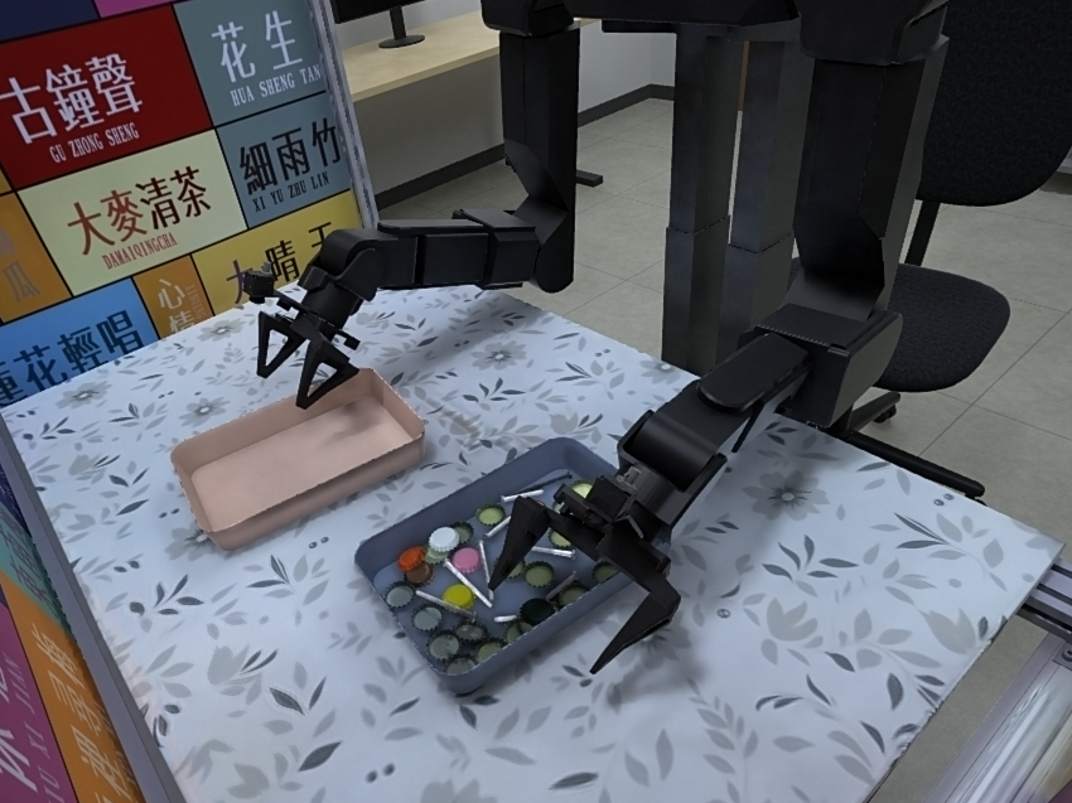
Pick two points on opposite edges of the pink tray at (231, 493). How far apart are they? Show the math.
Real size ≈ 27.3 cm
Edges: (189, 504), (406, 403)
Apparent size = √((406 - 189)² + (504 - 403)²) = 239 px
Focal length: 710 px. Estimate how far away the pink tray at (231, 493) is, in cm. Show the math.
Distance from the camera = focal length × real size / apparent size = 710 × 27.3 / 239 = 81.1 cm
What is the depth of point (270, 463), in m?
0.854
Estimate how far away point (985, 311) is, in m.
1.346
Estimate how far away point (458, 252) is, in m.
0.902
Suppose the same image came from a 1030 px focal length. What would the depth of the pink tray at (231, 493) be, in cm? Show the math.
Distance from the camera = focal length × real size / apparent size = 1030 × 27.3 / 239 = 117.7 cm
